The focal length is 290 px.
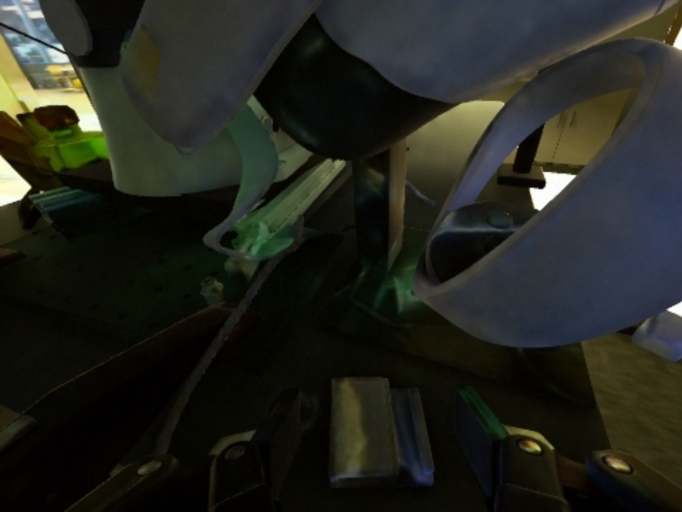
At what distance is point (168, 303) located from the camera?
0.202 metres

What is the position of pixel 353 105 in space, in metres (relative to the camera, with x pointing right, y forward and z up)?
(0.005, 0.086, 0.044)

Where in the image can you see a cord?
(164, 447)

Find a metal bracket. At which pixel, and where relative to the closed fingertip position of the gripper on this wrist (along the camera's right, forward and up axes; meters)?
(368,428), offset (-0.004, -0.003, -0.010)

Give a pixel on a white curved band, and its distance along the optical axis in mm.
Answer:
[485,266], 57 mm

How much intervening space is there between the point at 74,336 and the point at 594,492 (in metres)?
0.266

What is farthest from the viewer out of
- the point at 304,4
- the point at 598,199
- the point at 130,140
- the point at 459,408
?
the point at 130,140

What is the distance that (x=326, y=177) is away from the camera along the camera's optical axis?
34.8 cm

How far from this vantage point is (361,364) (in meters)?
0.163

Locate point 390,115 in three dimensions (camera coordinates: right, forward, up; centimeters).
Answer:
(1.6, 9.0, 4.4)

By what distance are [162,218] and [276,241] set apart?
14.7cm

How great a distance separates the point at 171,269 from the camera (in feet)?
0.767

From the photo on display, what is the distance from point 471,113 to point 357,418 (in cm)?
87.1

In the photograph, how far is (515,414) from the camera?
0.430ft

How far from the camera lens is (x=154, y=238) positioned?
27.6 cm

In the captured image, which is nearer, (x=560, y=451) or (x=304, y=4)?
(x=304, y=4)

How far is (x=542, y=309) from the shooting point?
0.058 metres

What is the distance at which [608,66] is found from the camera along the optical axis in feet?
0.232

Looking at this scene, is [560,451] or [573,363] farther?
[573,363]

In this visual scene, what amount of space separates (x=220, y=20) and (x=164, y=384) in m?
0.136
